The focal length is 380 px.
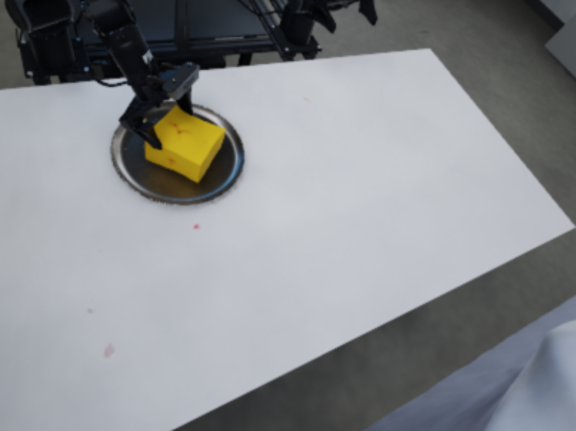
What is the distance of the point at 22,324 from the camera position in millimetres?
581

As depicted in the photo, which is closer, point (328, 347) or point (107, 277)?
point (107, 277)

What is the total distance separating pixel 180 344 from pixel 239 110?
1.736 ft

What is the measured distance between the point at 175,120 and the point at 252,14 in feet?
1.826

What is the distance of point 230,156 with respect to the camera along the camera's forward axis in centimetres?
82.1

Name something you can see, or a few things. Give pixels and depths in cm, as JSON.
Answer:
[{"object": "yellow sponge", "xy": [199, 147], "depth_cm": 72.0}]

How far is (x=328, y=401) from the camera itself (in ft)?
4.514

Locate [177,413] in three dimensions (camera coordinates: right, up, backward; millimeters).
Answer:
(-162, -288, -586)

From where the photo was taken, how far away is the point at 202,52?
3.264 feet

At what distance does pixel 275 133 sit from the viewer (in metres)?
0.887

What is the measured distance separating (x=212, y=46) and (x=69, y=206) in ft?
1.868

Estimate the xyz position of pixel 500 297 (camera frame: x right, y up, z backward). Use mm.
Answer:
(980, -371, -1786)

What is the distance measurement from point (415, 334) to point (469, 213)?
0.810m

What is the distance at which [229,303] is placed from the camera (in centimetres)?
67.9

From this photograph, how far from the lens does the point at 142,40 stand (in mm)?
585

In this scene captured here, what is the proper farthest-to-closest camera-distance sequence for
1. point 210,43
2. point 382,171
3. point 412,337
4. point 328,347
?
1. point 412,337
2. point 210,43
3. point 382,171
4. point 328,347

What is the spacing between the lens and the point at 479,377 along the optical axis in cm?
124.3

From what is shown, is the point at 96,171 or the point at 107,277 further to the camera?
the point at 96,171
